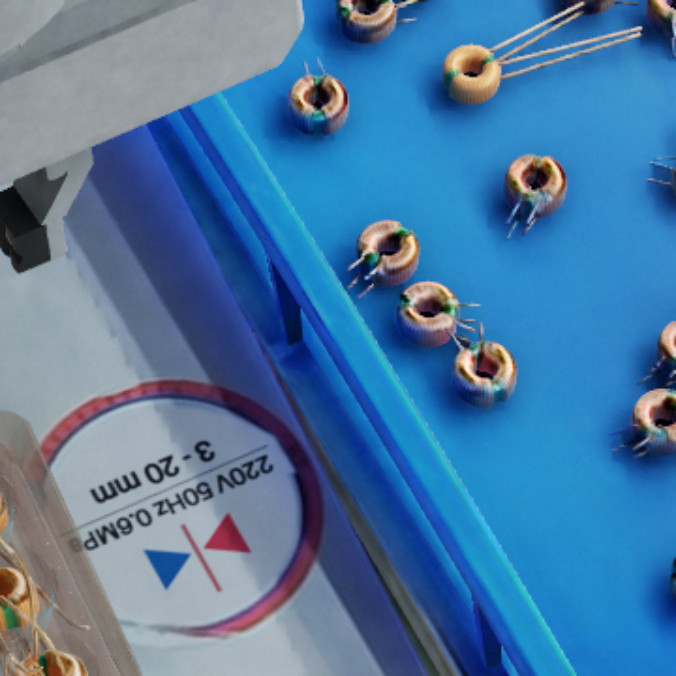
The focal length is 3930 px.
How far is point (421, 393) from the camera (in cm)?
135.1
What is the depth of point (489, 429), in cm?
134.3
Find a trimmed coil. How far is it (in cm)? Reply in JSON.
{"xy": [434, 333], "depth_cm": 135.2}
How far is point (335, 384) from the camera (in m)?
1.349
